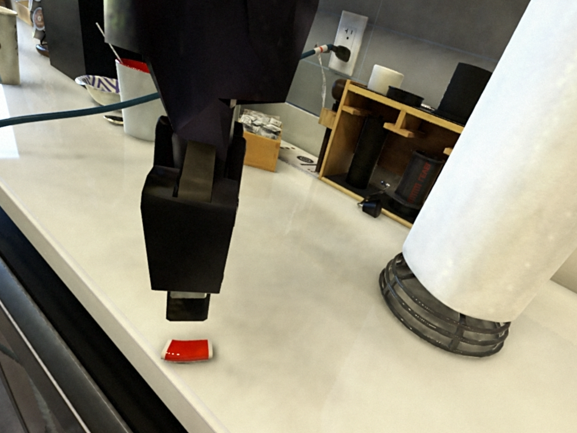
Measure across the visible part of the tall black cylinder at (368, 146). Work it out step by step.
Physical size ≈ 15.0 cm
Edge pixels: (353, 186), (381, 115)
Apparent size = sqrt((381 - 353)^2 + (186 - 115)^2) = 76 px
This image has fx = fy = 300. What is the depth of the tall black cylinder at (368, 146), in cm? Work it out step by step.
Depth = focal length * physical size / apparent size = 300 * 15.0 / 76 = 59.2 cm
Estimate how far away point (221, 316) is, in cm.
26.4
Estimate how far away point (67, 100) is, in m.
0.584
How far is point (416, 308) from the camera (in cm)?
36.6
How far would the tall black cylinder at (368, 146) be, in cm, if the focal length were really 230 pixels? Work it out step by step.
Depth = focal length * physical size / apparent size = 230 * 15.0 / 76 = 45.4 cm
